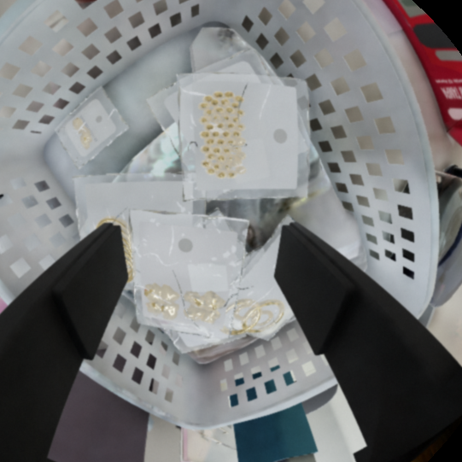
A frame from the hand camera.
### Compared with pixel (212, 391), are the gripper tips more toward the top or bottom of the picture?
The gripper tips are nearer the top of the picture than pixel (212, 391).

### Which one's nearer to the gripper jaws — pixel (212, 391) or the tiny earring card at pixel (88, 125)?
Comparing distances from the fingertips to pixel (212, 391) and to the tiny earring card at pixel (88, 125), the shorter one belongs to the tiny earring card at pixel (88, 125).

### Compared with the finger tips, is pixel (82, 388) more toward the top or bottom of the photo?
Pixel (82, 388) is closer to the bottom edge than the finger tips.

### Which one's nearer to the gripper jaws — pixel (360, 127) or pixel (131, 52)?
Comparing distances from the fingertips to pixel (360, 127) and to pixel (131, 52), the shorter one belongs to pixel (360, 127).

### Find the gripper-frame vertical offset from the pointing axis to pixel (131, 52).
The up/down offset of pixel (131, 52) from the tool axis, in the gripper's frame, is 9.6 cm up.

